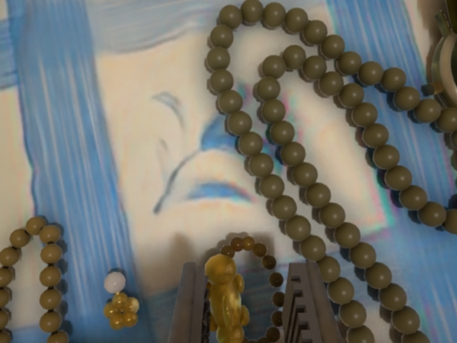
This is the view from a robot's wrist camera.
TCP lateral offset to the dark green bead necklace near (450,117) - 2.8 in to the right.
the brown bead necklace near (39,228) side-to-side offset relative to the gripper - 2.7 in to the left.
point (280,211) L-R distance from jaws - 0.5 in to the right.
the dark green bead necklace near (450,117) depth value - 4.9 in.
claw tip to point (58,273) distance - 2.4 in.
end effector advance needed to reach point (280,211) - 1.1 in.
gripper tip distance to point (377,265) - 1.9 in.
